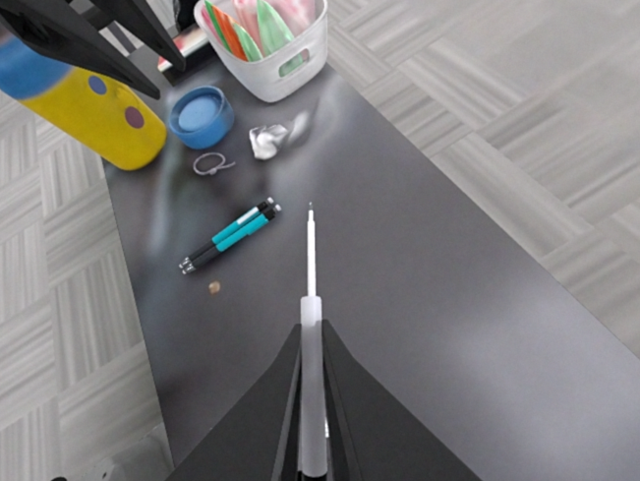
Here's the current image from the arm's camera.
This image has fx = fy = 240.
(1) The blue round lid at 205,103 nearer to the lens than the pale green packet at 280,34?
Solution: no
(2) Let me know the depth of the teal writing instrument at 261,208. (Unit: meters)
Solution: Roughly 0.286 m.
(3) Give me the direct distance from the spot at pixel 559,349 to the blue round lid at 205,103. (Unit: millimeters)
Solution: They're about 489 mm apart.
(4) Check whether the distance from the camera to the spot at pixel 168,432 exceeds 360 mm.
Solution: no
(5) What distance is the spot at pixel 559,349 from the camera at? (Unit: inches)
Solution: Somewhere near 7.7 in.
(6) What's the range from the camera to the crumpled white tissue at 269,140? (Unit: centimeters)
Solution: About 30.5 cm from the camera.
